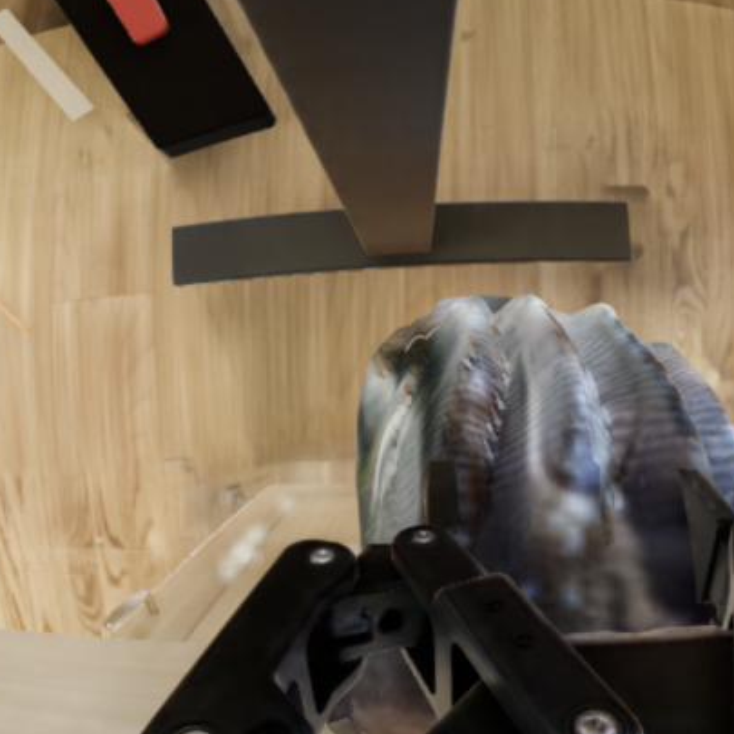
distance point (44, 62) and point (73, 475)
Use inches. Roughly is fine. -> 28 in
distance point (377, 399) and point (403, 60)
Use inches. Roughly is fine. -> 6 in
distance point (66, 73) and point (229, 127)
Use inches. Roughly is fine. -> 14 in
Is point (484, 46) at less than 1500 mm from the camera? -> Yes
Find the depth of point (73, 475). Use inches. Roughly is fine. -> 39 in
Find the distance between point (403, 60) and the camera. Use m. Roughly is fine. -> 0.27 m
